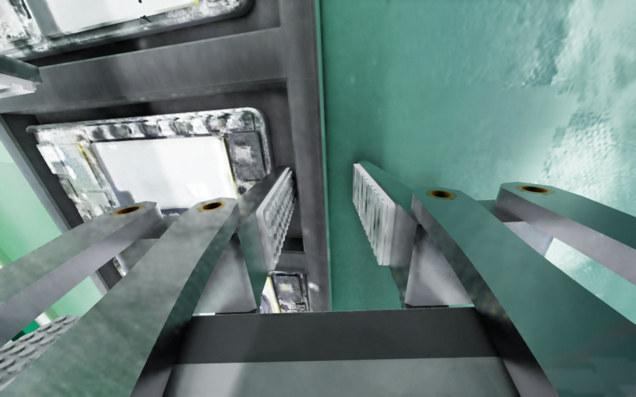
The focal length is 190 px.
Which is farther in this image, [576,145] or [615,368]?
[576,145]

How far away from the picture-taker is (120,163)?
0.369 feet

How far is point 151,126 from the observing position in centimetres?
10.1

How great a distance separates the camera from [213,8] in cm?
7.6

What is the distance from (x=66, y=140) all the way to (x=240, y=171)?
11.5 centimetres

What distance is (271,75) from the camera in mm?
75

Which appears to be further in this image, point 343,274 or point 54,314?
point 54,314

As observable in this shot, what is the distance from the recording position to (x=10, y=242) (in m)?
0.215

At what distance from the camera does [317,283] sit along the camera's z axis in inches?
4.47

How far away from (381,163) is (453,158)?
0.115ft

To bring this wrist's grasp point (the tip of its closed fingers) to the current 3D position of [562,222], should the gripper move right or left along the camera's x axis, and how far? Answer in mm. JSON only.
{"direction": "right", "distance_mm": 37}

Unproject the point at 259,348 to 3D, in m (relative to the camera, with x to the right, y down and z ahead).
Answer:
(-0.006, 0.016, 0.020)

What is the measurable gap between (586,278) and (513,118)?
0.349ft

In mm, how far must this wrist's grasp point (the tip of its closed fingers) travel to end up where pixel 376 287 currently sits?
88

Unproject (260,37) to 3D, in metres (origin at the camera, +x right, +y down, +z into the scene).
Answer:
(-0.022, -0.061, 0.071)

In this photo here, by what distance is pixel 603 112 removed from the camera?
80mm

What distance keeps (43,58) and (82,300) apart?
0.928 ft

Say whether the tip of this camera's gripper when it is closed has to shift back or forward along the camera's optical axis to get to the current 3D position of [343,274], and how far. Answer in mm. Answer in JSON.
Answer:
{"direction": "forward", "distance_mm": 33}

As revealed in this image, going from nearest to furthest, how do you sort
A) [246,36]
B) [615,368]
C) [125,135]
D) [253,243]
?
1. [615,368]
2. [253,243]
3. [246,36]
4. [125,135]

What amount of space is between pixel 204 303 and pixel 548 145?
0.151 meters

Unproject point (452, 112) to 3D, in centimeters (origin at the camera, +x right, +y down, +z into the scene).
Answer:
(6.3, -4.1, 8.9)

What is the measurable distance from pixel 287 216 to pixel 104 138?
0.394 feet

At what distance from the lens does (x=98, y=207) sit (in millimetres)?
131

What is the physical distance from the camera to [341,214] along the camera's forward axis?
0.119 metres

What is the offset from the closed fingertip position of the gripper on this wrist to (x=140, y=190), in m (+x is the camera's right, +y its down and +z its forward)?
(-0.114, 0.002, 0.014)

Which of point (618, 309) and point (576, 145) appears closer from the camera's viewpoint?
point (576, 145)

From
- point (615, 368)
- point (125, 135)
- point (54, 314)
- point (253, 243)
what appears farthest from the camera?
point (54, 314)
